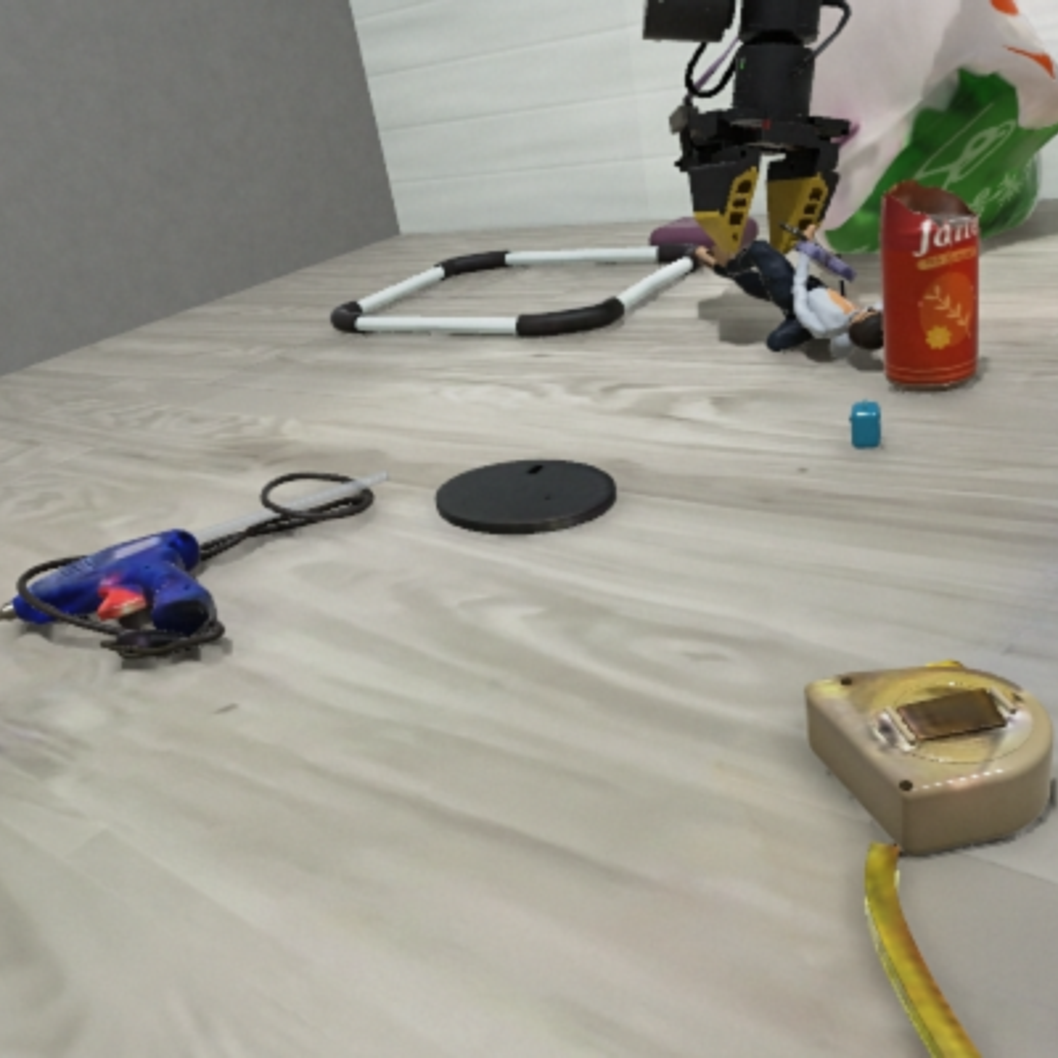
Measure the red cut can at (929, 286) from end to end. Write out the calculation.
Actual span ≈ 13.2 cm
Opposite edges: (929, 188), (929, 394)
Span in pixels = 394 - 188 = 206 px
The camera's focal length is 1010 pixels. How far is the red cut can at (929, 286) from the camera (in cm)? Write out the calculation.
Depth = focal length × actual span / span in pixels = 1010 × 13.2 / 206 = 64.7 cm
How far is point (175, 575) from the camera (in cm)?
55.0
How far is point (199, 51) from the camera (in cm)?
137.8
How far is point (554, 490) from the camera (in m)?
0.607
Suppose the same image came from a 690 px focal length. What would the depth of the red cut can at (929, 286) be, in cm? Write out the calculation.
Depth = focal length × actual span / span in pixels = 690 × 13.2 / 206 = 44.2 cm
